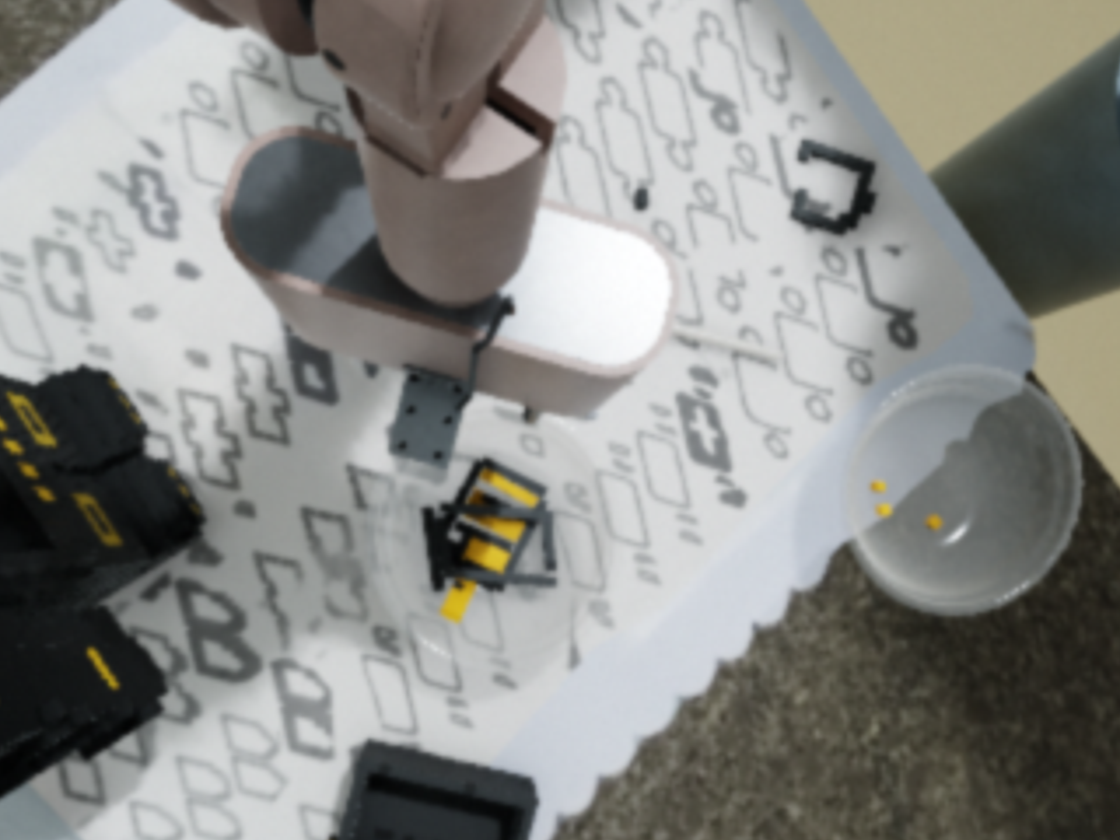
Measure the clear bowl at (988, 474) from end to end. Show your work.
True size ≈ 15.6 cm
Edge pixels: (871, 578), (1049, 400)
Size in pixels = √((1049 - 871)² + (578 - 400)²) = 252 px
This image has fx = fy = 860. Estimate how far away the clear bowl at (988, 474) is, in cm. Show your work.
Depth = focal length · true size / size in pixels = 860 · 15.6 / 252 = 53.2 cm
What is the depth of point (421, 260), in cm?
23.0
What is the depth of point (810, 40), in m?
0.58
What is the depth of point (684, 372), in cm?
56.6
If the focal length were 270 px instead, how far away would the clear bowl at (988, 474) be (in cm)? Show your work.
Depth = focal length · true size / size in pixels = 270 · 15.6 / 252 = 16.7 cm
